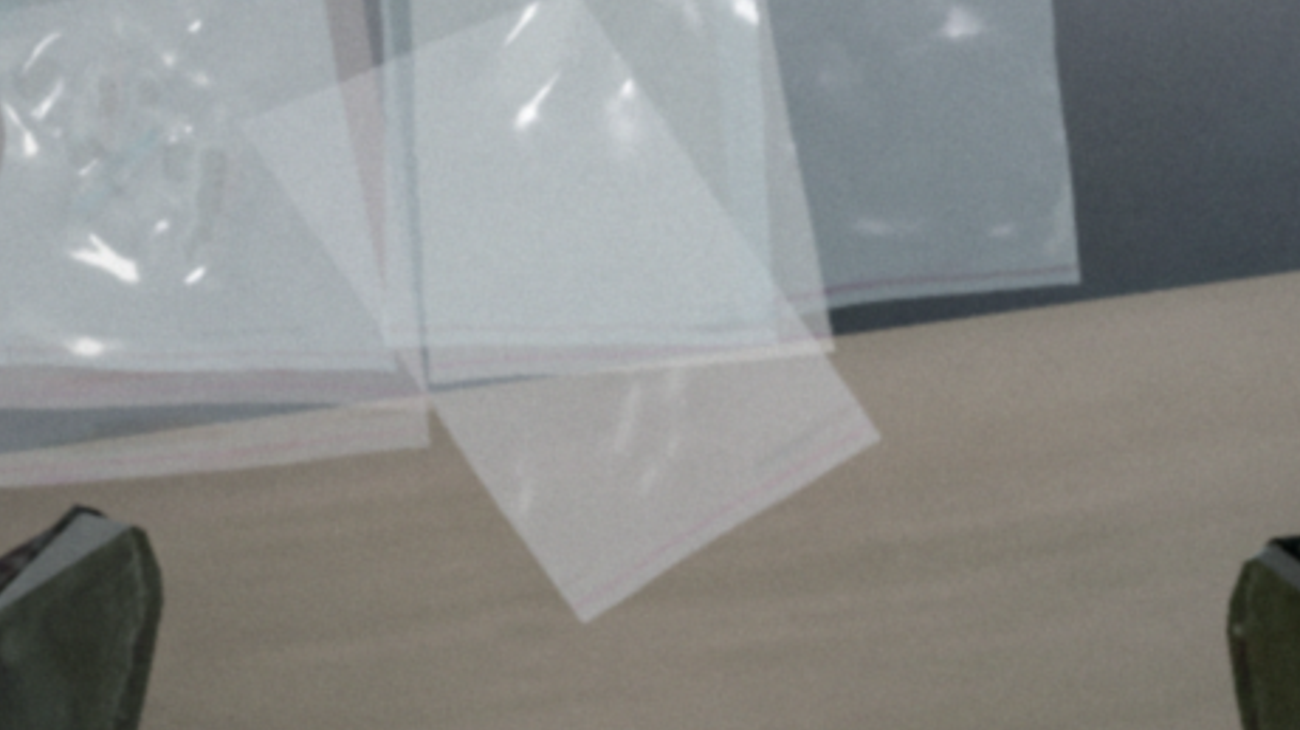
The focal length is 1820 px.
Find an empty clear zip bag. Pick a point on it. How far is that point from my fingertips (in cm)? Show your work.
Where the fingertips would meet: pixel (683, 515), depth ≈ 14.0 cm
Empty clear zip bag: pixel (322, 427), depth ≈ 35.6 cm
Ahead = object depth - fingertip depth = 35.6 - 14.0 = 21.6 cm
Right of the fingertips ≈ -7.1 cm
Down from the fingertips ≈ 2.3 cm
Distance = √(ahead² + right² + down²) = √(21.6² + (-7.1)² + 2.3²) = 22.9 cm
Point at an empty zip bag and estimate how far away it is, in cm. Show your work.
Pixel: (497, 176)
Opposite edges: (384, 73), (718, 70)
Apparent span = √((718 - 384)² + (73 - 70)²) = 334 px
Physical span ≈ 6.4 cm
Depth = focal length × physical span / apparent span = 1820 × 6.4 / 334 = 34.9 cm
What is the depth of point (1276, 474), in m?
0.38
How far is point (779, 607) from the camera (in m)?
0.37
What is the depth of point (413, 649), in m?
0.36
